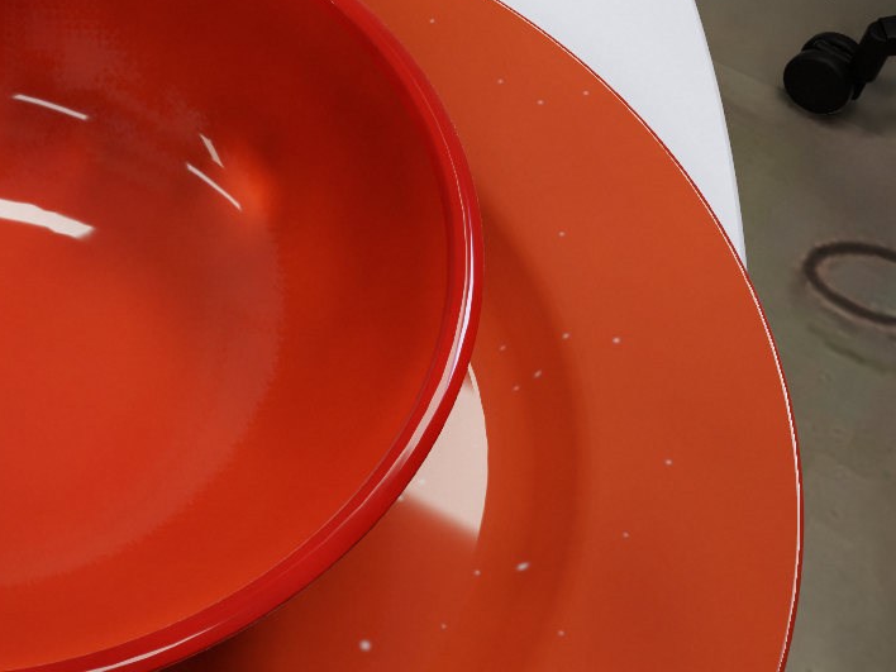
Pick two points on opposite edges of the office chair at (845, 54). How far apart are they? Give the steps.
True size ~ 10.2 cm
Opposite edges: (798, 106), (880, 17)
Apparent size = sqrt((880 - 798)**2 + (106 - 17)**2) = 121 px
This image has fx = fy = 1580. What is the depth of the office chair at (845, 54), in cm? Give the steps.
Depth = focal length * true size / apparent size = 1580 * 10.2 / 121 = 133.2 cm
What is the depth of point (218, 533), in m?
0.26
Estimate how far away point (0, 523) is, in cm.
27.1
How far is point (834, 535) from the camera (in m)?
1.13
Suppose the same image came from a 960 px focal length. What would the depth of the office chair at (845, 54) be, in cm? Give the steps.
Depth = focal length * true size / apparent size = 960 * 10.2 / 121 = 80.9 cm
